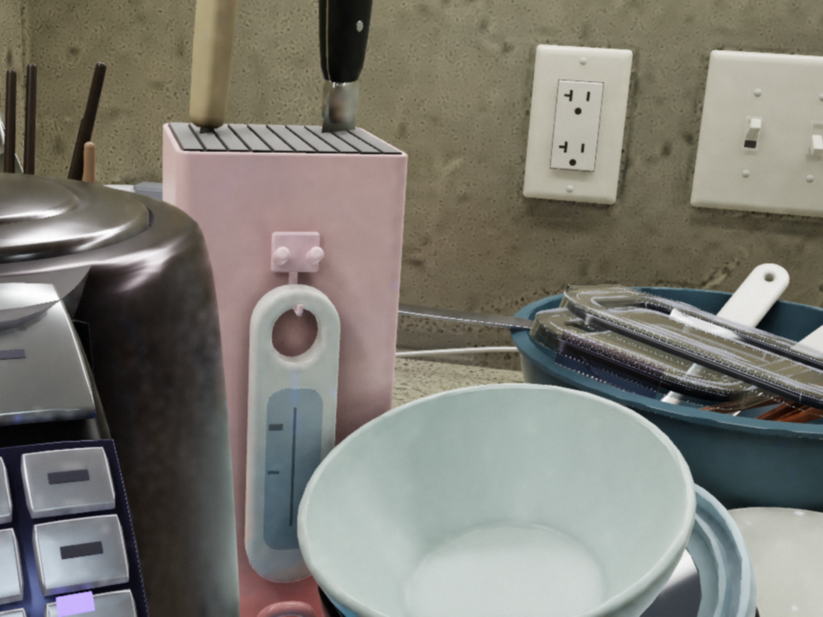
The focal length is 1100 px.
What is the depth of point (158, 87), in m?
0.900
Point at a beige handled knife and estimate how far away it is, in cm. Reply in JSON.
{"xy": [208, 15], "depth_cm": 47.3}
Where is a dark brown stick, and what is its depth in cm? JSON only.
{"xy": [88, 132], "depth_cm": 42.6}
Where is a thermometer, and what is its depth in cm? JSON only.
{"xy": [290, 449], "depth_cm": 46.9}
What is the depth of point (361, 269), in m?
0.470
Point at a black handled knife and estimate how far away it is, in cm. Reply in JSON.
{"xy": [353, 29], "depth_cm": 49.7}
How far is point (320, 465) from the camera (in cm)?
45.2
